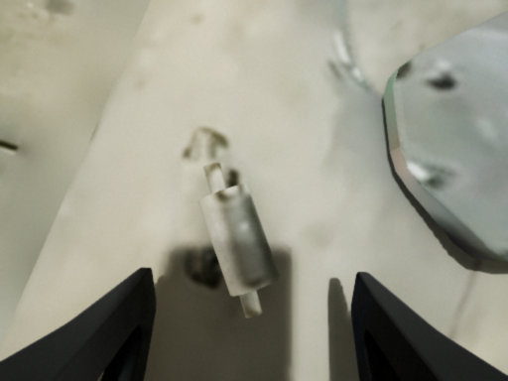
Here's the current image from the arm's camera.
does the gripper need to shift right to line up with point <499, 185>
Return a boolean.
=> True
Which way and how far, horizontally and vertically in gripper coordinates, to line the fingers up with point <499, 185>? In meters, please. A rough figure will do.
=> Go 0.07 m to the right and 0.02 m up.
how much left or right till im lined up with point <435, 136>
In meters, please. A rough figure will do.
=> 0.06 m to the right, more or less.
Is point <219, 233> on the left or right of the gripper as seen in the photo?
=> Left, I think.
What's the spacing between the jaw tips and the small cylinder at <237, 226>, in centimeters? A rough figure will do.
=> About 2 cm from the small cylinder at <237, 226>.
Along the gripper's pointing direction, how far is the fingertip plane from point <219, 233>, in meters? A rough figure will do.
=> That'd be 0.02 m.
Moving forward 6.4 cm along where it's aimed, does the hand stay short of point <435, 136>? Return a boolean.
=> False
